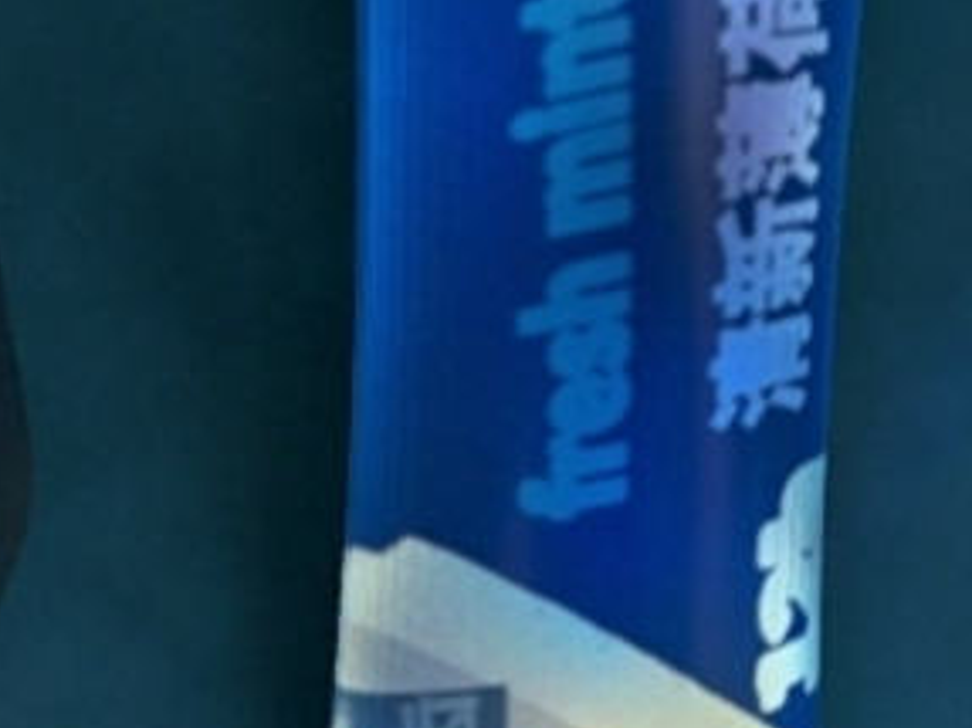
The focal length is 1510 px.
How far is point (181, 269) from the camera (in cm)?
13.2
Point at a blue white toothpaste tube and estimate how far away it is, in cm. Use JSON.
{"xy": [658, 137], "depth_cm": 9.7}
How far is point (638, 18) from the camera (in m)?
0.095
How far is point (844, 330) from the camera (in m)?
0.133
